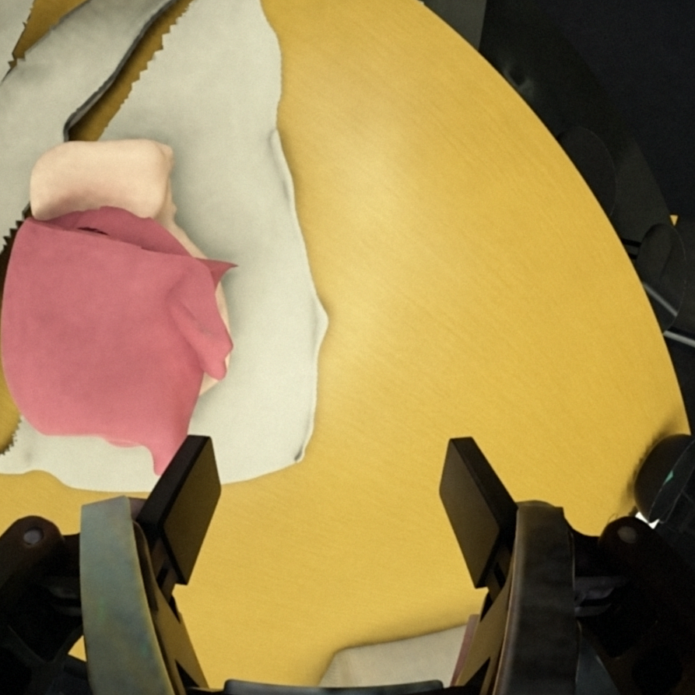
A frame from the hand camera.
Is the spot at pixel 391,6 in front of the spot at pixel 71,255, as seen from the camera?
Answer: no
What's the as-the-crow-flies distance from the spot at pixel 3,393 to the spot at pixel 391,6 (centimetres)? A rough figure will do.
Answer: Close to 43 centimeters.
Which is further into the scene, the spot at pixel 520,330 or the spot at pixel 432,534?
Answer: I'd go with the spot at pixel 432,534.
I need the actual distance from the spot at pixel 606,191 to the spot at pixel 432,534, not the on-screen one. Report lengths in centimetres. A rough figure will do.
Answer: That's roughly 119 centimeters.
